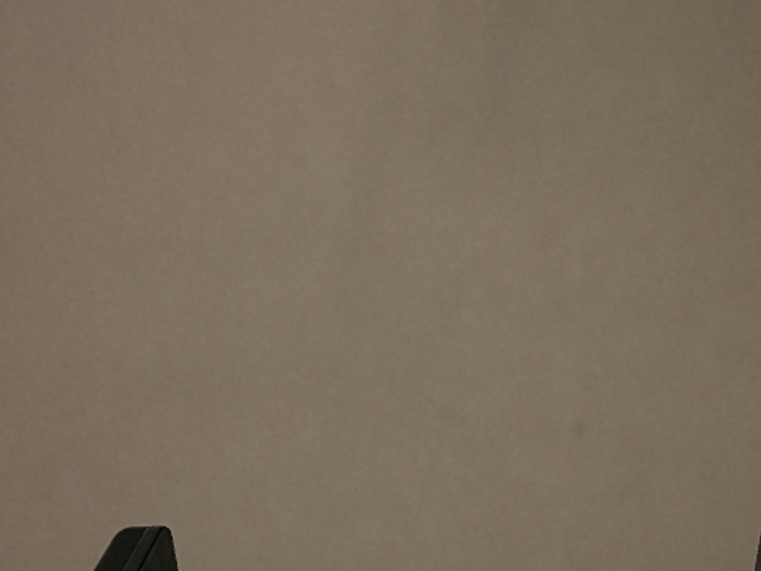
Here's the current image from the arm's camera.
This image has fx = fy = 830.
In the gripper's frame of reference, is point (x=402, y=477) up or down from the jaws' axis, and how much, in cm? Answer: The gripper should go 7.3 cm down.
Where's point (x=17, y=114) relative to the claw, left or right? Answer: It's left for point (x=17, y=114).
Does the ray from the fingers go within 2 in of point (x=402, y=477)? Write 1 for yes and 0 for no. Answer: 0
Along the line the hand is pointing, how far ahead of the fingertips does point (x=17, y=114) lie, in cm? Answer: 15.4 cm forward.
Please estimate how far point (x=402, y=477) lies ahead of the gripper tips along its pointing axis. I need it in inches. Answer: Point (x=402, y=477) is 4.6 in ahead.
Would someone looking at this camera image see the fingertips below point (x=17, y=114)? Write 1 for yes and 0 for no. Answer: 1.
